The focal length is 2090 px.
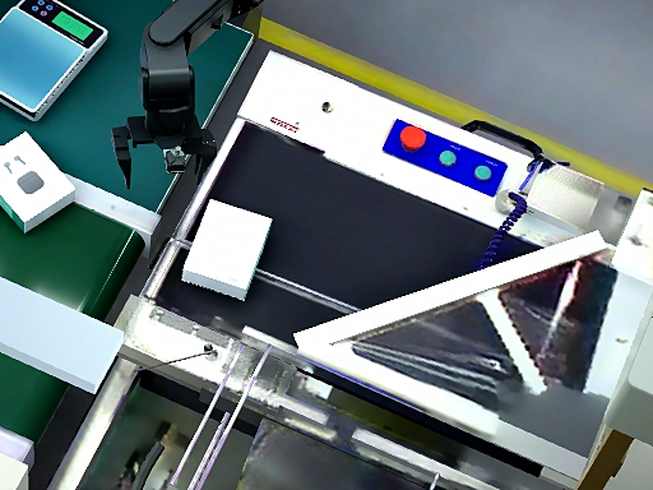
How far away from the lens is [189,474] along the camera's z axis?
125.39 inches

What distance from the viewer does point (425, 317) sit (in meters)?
3.084

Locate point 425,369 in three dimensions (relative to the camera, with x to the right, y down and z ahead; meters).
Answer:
(0.144, 0.181, 3.045)

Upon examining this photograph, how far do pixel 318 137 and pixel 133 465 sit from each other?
22.85 inches

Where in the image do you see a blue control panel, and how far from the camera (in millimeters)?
[458,171], 3252 millimeters

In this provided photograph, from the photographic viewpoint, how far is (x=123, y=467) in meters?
3.177

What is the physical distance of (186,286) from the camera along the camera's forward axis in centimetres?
310.4

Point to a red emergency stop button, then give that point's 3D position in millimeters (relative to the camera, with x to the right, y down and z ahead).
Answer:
[411, 138], at (131, -165, 3237)

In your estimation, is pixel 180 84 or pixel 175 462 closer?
pixel 180 84

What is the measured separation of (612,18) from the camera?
448.3 cm

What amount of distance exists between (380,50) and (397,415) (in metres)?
1.468

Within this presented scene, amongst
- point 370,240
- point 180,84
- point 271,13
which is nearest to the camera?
point 180,84

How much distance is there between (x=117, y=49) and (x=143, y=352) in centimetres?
59.2

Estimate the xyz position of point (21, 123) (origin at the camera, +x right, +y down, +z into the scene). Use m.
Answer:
(-0.482, -0.192, 3.296)

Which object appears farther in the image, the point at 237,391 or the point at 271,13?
the point at 271,13

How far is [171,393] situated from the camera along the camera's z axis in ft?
10.551

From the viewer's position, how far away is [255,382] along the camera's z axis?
3.037m

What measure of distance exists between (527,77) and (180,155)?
158.3cm

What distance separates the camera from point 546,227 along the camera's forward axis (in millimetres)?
3223
